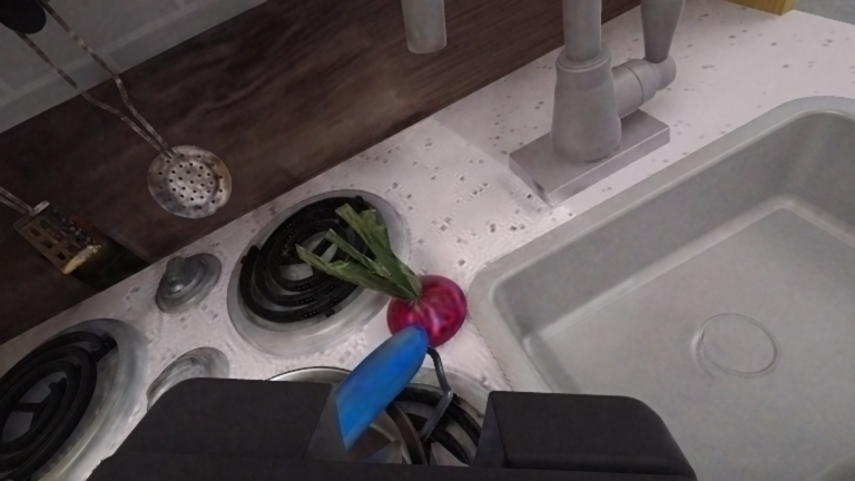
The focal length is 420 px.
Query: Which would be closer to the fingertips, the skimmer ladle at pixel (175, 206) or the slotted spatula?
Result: skimmer ladle
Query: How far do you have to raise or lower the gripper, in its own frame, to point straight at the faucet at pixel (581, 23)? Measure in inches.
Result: 5.7 up
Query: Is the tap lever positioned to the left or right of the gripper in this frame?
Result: right
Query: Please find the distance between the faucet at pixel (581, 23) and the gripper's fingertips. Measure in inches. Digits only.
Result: 8.4
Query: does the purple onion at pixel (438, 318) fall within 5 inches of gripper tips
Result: yes
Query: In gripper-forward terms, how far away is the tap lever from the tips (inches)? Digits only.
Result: 6.3
